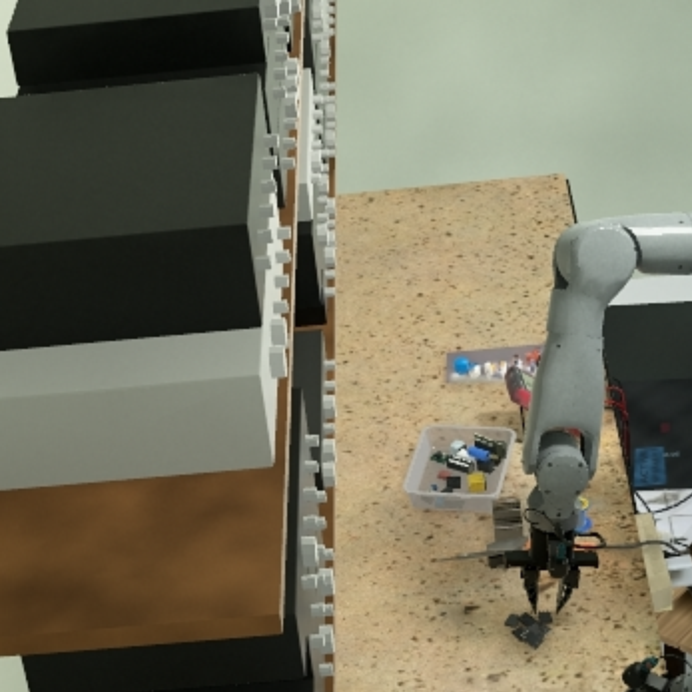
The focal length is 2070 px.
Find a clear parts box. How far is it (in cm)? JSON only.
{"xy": [427, 477], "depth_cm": 353.6}
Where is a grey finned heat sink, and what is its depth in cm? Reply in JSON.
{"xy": [505, 535], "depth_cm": 332.0}
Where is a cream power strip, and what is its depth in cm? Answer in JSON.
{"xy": [663, 589], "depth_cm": 323.8}
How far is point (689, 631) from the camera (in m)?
3.62
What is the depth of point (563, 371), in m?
3.02
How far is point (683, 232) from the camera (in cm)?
302.7
